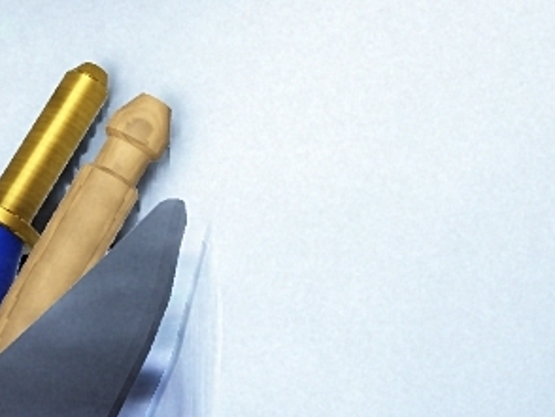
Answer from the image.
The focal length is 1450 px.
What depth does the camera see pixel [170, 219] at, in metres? ~0.079 m.
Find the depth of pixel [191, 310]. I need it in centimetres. ~7.2 cm.
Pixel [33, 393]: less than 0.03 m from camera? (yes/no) No.
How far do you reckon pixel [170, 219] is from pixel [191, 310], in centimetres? ~0.8 cm.
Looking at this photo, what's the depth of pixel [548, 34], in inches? ~7.7 in.
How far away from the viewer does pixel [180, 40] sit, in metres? ~0.245 m.
